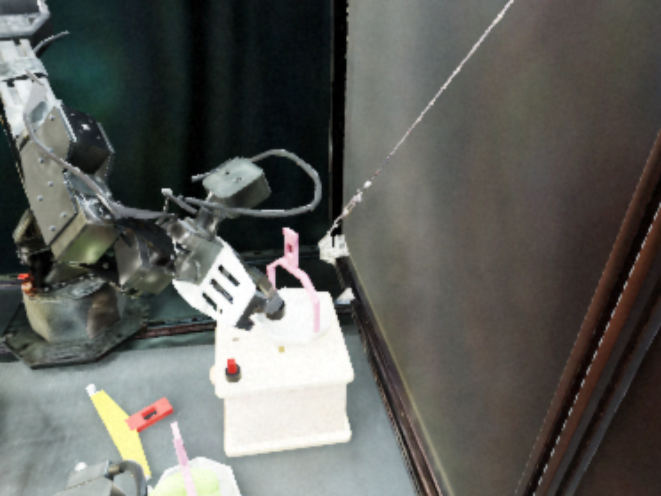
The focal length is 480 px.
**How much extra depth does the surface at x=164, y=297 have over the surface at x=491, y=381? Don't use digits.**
Forty-two centimetres

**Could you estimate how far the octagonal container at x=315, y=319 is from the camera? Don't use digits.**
Fifty-three centimetres

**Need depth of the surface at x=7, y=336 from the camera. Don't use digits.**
Sixty-seven centimetres

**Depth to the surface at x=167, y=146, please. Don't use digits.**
Seventy-six centimetres

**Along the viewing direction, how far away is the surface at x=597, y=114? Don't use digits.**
Twenty-four centimetres

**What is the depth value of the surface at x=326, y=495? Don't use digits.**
Fifty-two centimetres

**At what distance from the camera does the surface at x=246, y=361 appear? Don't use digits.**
Fifty-three centimetres

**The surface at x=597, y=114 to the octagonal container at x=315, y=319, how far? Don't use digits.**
Thirty-six centimetres

